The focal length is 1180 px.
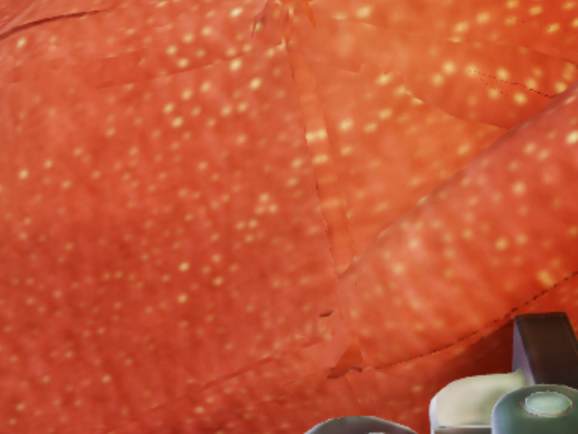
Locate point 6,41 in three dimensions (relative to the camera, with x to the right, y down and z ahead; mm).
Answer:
(-42, -26, 180)

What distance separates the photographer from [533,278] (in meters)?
0.148

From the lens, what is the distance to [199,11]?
0.547 ft

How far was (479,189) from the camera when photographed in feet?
0.493

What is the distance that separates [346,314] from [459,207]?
0.071ft

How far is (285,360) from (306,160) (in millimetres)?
29

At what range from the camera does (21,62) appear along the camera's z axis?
176mm

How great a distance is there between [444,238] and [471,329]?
1.3cm

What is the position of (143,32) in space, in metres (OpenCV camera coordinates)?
(-0.021, -0.026, 0.170)

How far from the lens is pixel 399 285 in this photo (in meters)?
0.154

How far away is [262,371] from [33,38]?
0.196 feet

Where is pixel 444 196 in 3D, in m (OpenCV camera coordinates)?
(0.020, -0.003, 0.153)

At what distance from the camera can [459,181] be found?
0.501ft

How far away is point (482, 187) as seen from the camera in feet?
0.492

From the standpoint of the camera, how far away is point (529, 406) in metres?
0.119

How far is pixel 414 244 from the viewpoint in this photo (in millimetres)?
153
